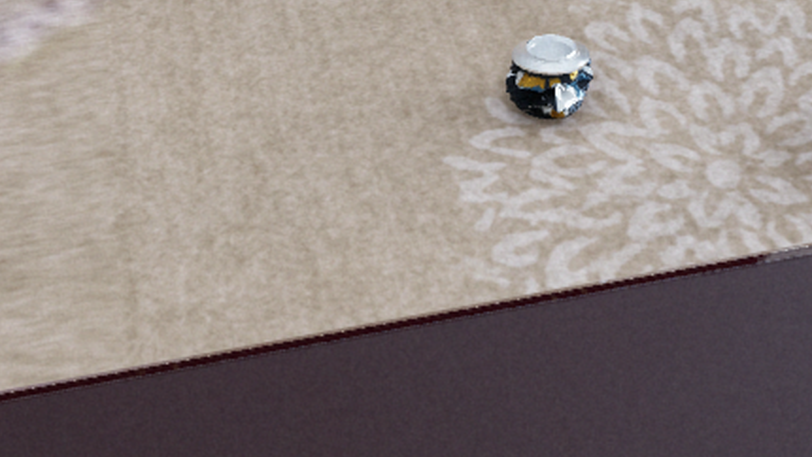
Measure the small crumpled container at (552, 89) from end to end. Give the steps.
Real size ≈ 6.9 cm
Endpoints: (539, 118), (559, 35)
Apparent size = √((559 - 539)² + (118 - 35)²) = 85 px
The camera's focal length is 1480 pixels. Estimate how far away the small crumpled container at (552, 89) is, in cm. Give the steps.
Depth = focal length · real size / apparent size = 1480 · 6.9 / 85 = 120.1 cm
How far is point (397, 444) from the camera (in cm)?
43.7
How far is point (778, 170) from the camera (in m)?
1.147
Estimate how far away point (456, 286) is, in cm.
108.5
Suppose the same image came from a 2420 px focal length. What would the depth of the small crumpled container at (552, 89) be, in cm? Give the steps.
Depth = focal length · real size / apparent size = 2420 · 6.9 / 85 = 196.4 cm
